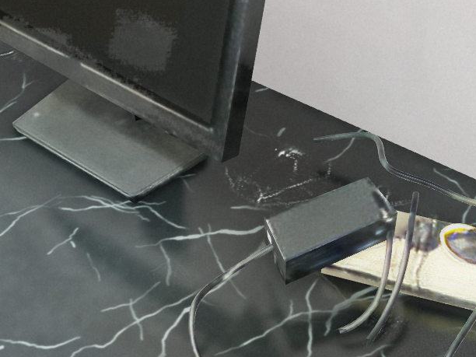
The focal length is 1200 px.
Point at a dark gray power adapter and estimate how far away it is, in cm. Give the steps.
Position in the image: (334, 231)
Edges: (317, 196), (345, 258)
Apparent size = √((345 − 317)² + (258 − 196)²) = 68 px
Physical size ≈ 5.7 cm
Distance from the camera = focal length × physical size ÷ apparent size = 1200 × 5.7 ÷ 68 = 100.6 cm
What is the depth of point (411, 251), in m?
0.989
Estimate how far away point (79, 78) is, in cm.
104.2
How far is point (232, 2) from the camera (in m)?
0.913
